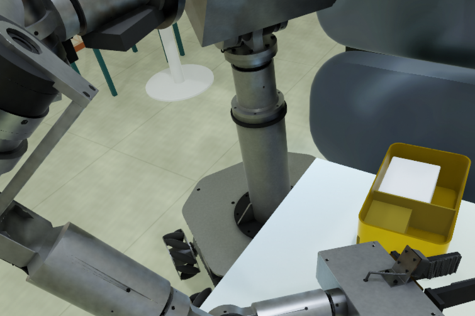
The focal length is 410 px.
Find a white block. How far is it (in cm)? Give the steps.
Position in the image: (408, 184)
Edge pixels: (385, 172), (435, 185)
Apparent span = sqrt((435 - 385)^2 + (185 - 172)^2) = 52 px
Actual span: about 8.5 cm
Depth = focal length * actual span / apparent span = 410 * 8.5 / 52 = 67.0 cm
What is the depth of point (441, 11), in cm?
83.7
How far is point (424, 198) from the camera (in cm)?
67.3
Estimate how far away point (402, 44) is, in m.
0.893
